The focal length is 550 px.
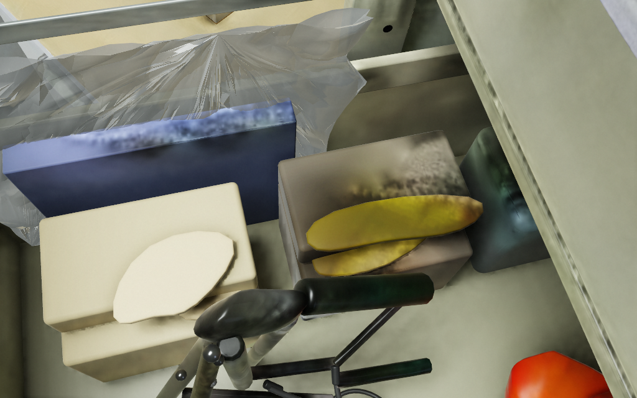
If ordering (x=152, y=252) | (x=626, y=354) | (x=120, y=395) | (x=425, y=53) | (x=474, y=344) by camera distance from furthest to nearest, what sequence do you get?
(x=474, y=344) > (x=120, y=395) > (x=425, y=53) > (x=152, y=252) > (x=626, y=354)

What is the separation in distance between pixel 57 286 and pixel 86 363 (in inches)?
2.14

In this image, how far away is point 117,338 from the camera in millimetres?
351

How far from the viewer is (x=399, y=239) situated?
13.83 inches

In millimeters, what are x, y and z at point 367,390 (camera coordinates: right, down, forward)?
(38, 147, 427)

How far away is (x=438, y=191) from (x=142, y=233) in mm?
195

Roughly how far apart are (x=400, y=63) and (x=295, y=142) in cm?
8.7

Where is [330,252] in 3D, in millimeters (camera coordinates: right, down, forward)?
(8, 36, 370)

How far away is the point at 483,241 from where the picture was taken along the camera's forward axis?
1.433ft

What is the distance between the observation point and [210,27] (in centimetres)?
76.2

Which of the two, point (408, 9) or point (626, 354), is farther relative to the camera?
point (408, 9)

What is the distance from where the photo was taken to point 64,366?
1.385 ft

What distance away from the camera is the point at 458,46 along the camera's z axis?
0.208 meters

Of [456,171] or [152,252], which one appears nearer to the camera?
[152,252]

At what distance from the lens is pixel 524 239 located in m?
0.395

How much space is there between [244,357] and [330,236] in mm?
126

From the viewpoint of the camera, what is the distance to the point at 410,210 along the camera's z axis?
35.7 centimetres
